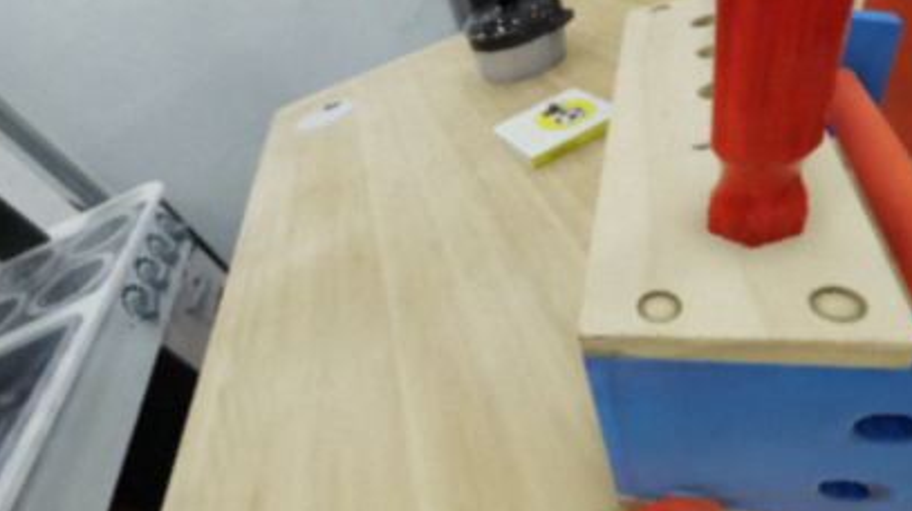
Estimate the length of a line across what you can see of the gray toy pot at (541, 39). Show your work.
Real size ~ 11.7 cm
Edges: (477, 68), (566, 35)
Size in the image = sqrt((566 - 477)**2 + (68 - 35)**2) = 95 px
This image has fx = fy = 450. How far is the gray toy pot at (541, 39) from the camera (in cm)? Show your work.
Depth = focal length * real size / size in the image = 450 * 11.7 / 95 = 55.4 cm
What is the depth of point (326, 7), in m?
1.12
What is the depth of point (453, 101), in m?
0.58
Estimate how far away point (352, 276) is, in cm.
37.5
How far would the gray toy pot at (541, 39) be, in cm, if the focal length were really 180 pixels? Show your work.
Depth = focal length * real size / size in the image = 180 * 11.7 / 95 = 22.2 cm
